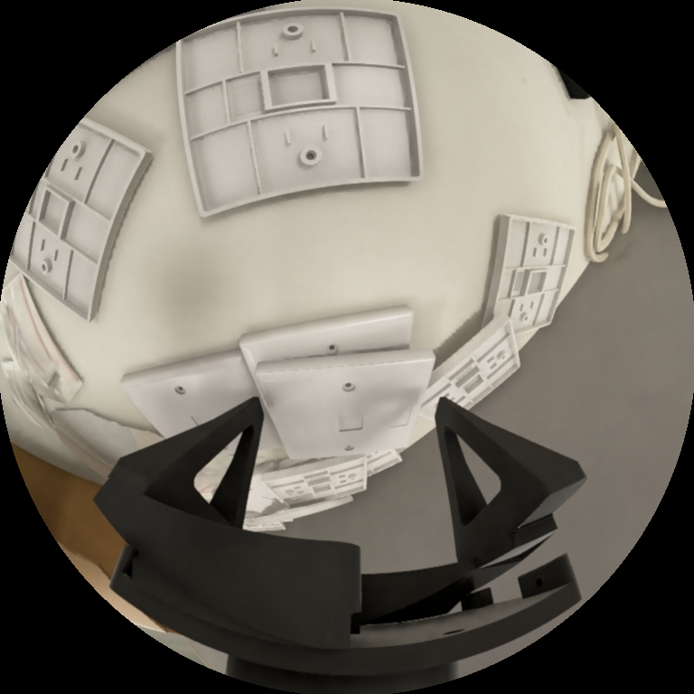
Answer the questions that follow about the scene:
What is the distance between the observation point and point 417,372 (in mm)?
116

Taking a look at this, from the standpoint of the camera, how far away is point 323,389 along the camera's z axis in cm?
11.5

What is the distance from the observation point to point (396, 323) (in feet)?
0.391

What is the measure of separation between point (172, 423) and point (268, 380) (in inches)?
3.38

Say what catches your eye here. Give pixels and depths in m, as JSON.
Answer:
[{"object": "white faceplate", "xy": [372, 403], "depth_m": 0.127}, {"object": "cream cord", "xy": [602, 257], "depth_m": 0.127}]

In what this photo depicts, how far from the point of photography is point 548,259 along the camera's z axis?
124mm

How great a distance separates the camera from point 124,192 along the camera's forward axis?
0.050m

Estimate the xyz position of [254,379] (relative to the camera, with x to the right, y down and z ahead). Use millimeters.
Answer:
(-49, 17, 119)

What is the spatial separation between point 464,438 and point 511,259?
0.365 ft

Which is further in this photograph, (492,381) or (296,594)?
(492,381)

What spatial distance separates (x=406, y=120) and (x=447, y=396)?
171 mm

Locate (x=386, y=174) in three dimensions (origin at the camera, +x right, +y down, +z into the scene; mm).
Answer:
(16, -70, 80)

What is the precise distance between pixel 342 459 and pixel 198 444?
0.454 ft

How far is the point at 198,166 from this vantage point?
0.196 feet

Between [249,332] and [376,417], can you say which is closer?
[249,332]

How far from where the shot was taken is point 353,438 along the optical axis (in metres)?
0.147

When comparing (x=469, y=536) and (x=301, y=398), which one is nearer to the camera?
(x=469, y=536)

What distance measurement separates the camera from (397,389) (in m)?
0.122
